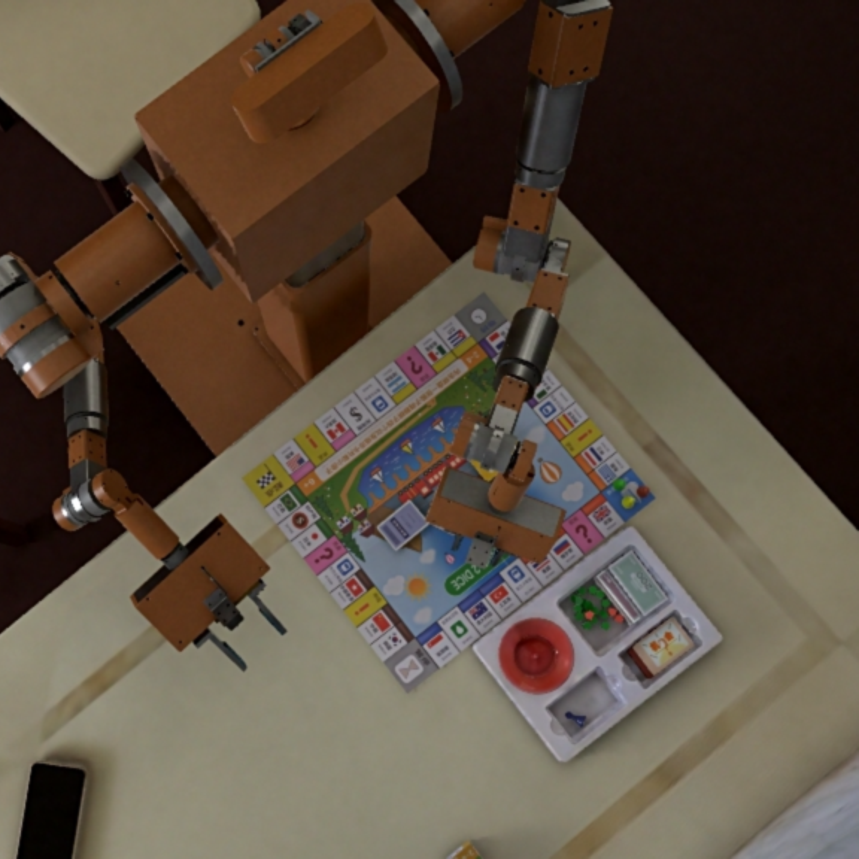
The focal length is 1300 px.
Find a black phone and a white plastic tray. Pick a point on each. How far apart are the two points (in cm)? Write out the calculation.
Black phone: at (45, 800), depth ~ 177.8 cm
White plastic tray: at (606, 697), depth ~ 176.9 cm
Difference across the image ~ 77.8 cm
Depth difference = 177.8 - 176.9 = 0.9 cm
Straight-line distance = sqrt(difference across the image**2 + depth difference**2) = sqrt(77.8**2 + 0.9**2) = 77.8 cm
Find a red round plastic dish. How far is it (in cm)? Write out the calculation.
Pixel: (543, 662)
Opposite edges: (536, 617), (536, 694)
Apparent size = 694 - 617 = 77 px
Physical size ~ 10.3 cm
Distance = focal length * physical size / apparent size = 1300 * 10.3 / 77 = 173.9 cm
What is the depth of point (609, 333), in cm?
185.3
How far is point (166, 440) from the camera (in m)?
2.63
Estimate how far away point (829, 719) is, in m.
1.75
